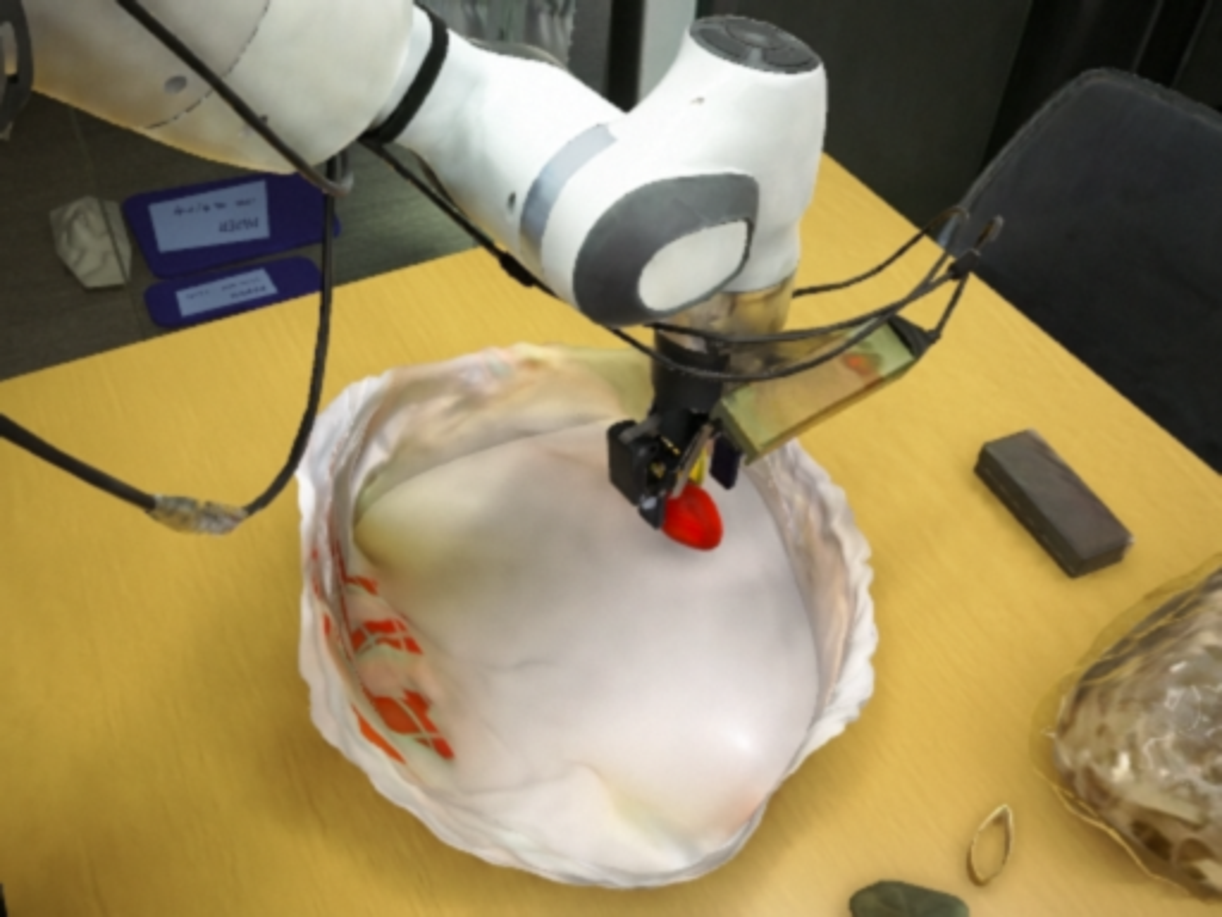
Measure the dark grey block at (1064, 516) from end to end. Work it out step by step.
Physical size: about 12.7 cm
Endpoints: (995, 439), (1109, 565)
Size in pixels = sqrt((1109 - 995)^2 + (565 - 439)^2) = 170 px
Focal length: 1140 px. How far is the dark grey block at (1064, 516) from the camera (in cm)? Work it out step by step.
Depth = focal length * physical size / size in pixels = 1140 * 12.7 / 170 = 85.2 cm
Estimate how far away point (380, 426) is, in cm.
83.0
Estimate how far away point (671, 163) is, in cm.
54.7
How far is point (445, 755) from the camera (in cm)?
71.5
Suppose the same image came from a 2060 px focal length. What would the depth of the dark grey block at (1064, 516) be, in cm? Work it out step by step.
Depth = focal length * physical size / size in pixels = 2060 * 12.7 / 170 = 153.9 cm
